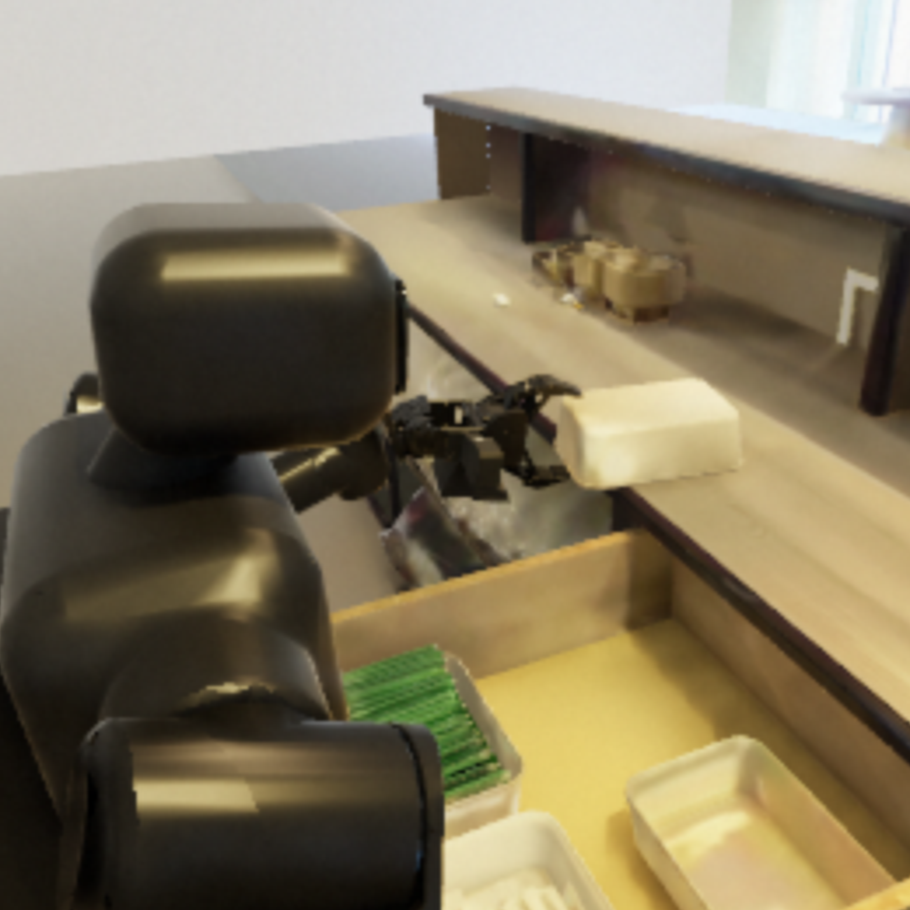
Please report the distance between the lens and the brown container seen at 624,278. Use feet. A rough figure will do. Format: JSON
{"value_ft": 5}
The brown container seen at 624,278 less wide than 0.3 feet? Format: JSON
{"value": false}
